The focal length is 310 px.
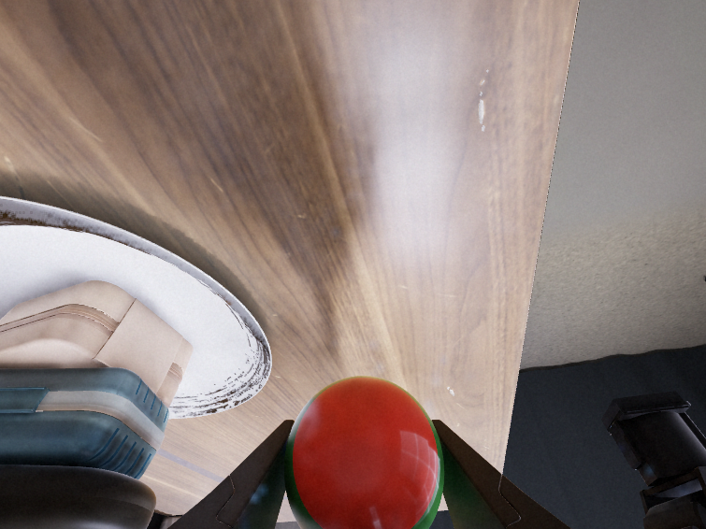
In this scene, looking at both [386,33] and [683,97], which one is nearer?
[386,33]

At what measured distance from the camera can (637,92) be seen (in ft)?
3.04

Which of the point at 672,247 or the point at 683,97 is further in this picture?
the point at 672,247

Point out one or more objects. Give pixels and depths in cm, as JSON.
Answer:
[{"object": "maraca", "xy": [396, 462], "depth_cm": 8.7}]

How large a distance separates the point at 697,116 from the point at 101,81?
150.2 centimetres

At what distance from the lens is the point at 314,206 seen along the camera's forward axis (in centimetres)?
17.5

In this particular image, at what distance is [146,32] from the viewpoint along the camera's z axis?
0.12 metres

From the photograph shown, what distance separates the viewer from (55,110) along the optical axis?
14.0cm

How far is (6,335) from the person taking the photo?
0.615ft

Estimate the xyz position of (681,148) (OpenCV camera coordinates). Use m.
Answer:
(1.098, -0.390, 1.039)

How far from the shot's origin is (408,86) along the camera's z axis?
13.6cm

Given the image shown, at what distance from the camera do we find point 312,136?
0.15 meters

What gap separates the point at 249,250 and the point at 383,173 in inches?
3.80

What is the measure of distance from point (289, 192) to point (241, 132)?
3.7 centimetres

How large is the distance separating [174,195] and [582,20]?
1.12 m

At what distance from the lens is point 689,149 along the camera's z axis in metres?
1.04

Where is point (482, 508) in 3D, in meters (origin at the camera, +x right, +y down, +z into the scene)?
(0.035, 0.067, 0.085)

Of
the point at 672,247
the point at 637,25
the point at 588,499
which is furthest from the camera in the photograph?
the point at 588,499
